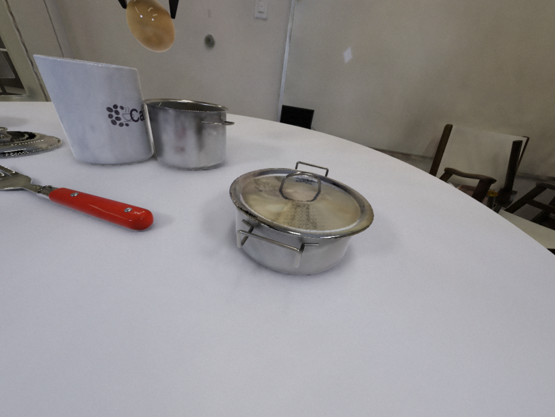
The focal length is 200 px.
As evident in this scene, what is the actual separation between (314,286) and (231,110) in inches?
55.14

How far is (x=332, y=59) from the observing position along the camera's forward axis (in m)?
1.103

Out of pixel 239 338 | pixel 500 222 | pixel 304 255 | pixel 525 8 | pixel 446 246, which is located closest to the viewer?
pixel 239 338

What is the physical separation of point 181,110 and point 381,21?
1.312 meters

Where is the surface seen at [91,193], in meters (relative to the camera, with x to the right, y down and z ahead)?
(-0.166, -0.013, 0.176)

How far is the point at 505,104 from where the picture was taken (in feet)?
3.687

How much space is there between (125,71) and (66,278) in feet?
0.677

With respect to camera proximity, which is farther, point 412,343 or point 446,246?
point 446,246

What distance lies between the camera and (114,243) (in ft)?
0.434

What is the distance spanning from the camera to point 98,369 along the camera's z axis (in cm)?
7.8

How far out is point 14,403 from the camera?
0.067 meters

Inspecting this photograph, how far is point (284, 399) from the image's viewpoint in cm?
7.8

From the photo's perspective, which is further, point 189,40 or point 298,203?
point 189,40

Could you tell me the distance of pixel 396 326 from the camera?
0.362ft

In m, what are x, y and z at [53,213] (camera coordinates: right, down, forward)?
(-0.169, 0.004, 0.148)

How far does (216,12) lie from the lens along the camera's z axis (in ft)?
3.474

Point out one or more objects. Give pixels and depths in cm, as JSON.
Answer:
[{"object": "brown egg", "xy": [146, 10], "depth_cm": 19.2}, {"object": "silver pot", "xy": [194, 145], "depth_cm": 22.8}, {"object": "fork", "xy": [118, 212], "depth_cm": 14.2}, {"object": "white mug", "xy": [79, 92], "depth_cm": 18.5}]

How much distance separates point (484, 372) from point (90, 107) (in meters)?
0.348
